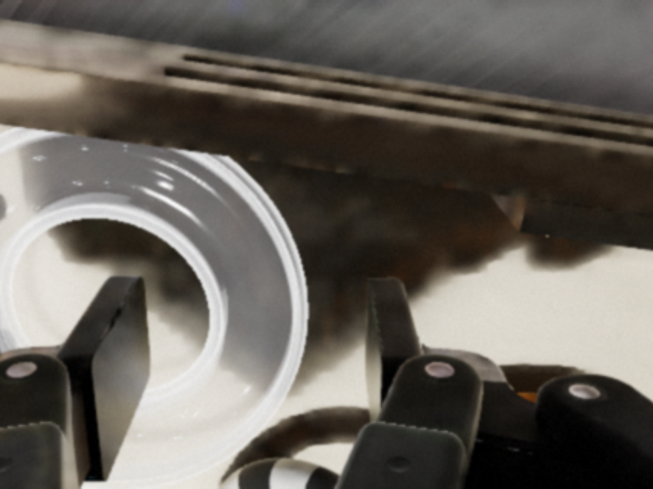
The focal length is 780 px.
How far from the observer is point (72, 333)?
0.410ft

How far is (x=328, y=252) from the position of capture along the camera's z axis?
0.568ft

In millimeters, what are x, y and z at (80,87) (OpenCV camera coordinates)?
(-34, -22, 109)

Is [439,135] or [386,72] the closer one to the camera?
[439,135]

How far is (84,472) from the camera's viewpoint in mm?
119

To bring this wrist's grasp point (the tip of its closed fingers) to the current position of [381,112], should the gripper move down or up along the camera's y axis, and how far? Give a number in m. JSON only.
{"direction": "up", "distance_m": 0.034}

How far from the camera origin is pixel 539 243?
17.3 cm

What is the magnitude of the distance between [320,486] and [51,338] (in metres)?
0.070

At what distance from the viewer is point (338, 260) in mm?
174

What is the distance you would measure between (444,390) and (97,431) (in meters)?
0.054

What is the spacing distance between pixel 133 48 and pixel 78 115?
37mm

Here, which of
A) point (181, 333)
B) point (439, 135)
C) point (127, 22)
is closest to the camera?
point (439, 135)

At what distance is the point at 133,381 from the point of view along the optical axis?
14.3 centimetres

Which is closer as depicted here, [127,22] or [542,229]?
[542,229]

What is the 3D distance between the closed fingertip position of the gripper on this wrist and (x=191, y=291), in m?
0.025

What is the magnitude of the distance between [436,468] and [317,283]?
0.097 m

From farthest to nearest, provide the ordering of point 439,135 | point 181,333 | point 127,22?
point 181,333 > point 127,22 > point 439,135

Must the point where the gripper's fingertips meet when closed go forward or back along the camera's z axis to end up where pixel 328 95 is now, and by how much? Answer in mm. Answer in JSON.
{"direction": "back", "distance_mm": 28}

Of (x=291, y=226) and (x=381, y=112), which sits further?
(x=291, y=226)

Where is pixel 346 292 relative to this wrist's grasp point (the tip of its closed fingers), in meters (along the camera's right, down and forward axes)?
(0.018, -0.003, 0.020)

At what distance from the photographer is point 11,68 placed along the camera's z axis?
108 millimetres

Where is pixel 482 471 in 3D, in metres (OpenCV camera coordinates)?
(0.021, 0.030, 0.105)

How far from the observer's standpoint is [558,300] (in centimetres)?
17.8

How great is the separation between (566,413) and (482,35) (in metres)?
0.089

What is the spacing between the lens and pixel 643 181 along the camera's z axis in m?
0.115

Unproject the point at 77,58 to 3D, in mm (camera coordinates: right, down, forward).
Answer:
(-39, -29, 120)

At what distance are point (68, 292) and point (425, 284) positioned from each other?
0.080 m
